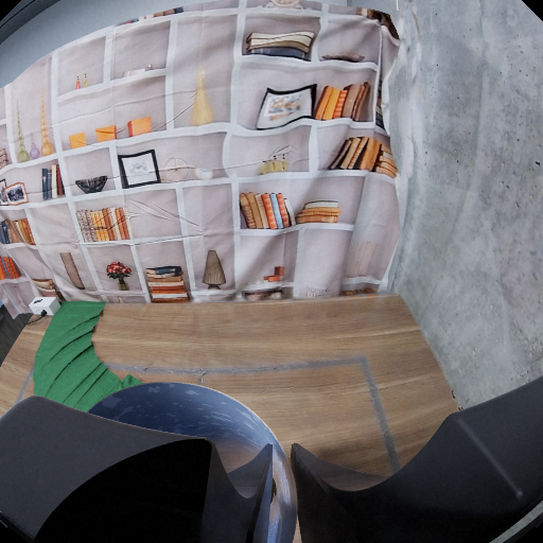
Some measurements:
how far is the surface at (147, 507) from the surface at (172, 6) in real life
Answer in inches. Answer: ~63.2 inches
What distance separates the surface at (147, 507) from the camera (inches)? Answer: ~0.6 inches
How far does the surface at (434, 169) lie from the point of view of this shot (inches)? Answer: ~22.2 inches
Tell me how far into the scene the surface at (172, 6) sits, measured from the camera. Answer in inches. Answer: ~27.9 inches
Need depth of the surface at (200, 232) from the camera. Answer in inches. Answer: ~27.3 inches
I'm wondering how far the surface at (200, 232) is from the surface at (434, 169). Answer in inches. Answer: ~27.0 inches
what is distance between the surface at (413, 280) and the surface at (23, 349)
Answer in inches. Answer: ~55.2 inches
